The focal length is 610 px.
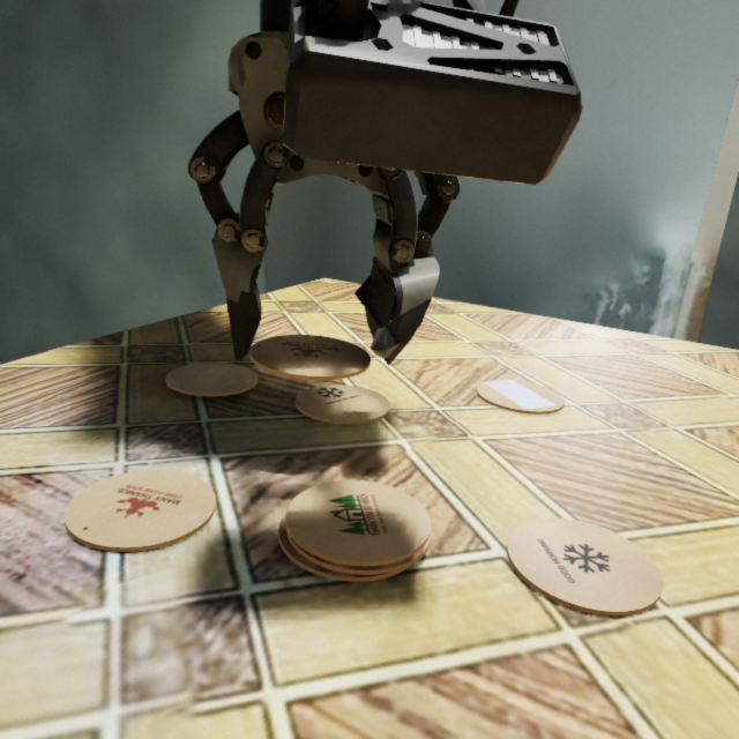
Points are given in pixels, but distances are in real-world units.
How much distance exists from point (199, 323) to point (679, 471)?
35.0 cm

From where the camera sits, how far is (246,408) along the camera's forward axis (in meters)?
0.33

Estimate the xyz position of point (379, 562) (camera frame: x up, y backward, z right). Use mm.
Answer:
(-64, -201, 3)

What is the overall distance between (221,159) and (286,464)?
131mm

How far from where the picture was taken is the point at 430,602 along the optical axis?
196 millimetres

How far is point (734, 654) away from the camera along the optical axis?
184mm

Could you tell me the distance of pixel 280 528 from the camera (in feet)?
0.73

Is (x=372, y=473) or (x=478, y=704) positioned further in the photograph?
(x=372, y=473)

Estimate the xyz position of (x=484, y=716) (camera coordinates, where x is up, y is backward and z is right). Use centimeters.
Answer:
(-8.9, -15.6, 3.0)

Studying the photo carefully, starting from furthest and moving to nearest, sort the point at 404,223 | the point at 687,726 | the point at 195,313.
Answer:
the point at 195,313, the point at 404,223, the point at 687,726

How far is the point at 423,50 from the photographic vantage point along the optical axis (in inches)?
5.22

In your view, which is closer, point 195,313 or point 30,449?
point 30,449

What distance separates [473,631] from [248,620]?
68 millimetres

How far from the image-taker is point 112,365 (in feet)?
1.24

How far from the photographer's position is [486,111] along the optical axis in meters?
0.14

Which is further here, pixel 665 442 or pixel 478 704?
pixel 665 442

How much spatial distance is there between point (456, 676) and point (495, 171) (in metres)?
0.14

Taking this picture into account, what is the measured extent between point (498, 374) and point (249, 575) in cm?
26.0

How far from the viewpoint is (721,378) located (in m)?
0.45

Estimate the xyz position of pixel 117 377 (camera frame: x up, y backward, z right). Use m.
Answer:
(-0.004, -0.359, -0.149)

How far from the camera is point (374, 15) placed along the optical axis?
136 mm

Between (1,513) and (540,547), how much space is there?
19.9cm

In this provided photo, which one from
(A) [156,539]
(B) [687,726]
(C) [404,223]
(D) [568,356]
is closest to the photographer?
(B) [687,726]
